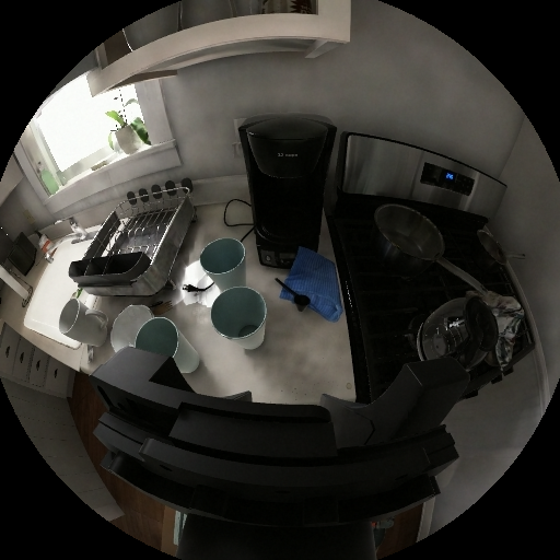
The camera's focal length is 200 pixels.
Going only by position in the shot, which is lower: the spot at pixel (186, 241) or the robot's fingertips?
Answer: The robot's fingertips.
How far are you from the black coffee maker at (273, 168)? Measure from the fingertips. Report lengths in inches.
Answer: 14.3 inches.
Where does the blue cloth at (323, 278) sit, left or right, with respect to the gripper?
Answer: Right.
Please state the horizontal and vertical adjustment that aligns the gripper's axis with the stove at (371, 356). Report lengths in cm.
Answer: Right by 15.9 centimeters; down by 11.5 centimeters.
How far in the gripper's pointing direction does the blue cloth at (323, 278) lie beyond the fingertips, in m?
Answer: 0.367 meters.
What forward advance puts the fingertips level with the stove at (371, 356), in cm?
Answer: 19.0 centimeters.
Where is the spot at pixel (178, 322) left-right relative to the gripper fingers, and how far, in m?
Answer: Left by 0.256 meters.
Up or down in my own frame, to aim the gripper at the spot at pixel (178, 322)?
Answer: Down.
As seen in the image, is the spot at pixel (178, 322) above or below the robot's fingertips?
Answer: Above.
